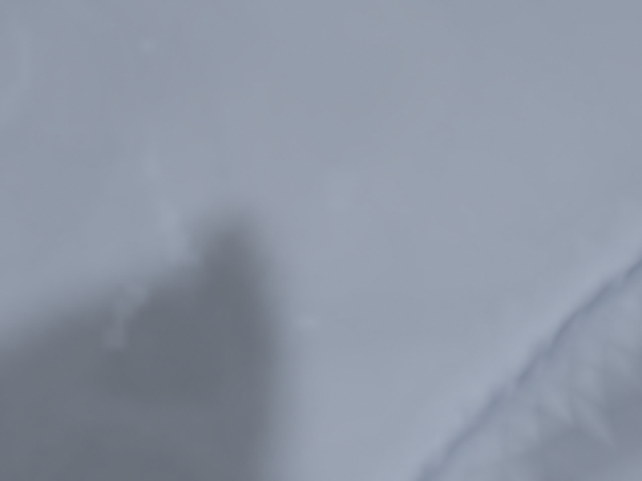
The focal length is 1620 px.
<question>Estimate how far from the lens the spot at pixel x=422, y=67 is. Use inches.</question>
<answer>Somewhere near 14.8 in.</answer>
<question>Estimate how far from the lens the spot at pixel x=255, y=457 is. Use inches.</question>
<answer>Somewhere near 12.4 in.</answer>
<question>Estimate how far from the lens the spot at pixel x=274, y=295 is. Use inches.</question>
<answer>Somewhere near 13.3 in.</answer>
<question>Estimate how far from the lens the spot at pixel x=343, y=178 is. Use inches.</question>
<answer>Somewhere near 14.1 in.</answer>
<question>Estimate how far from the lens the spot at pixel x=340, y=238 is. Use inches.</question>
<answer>Somewhere near 13.7 in.</answer>
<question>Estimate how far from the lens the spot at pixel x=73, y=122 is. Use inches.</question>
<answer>Somewhere near 14.7 in.</answer>
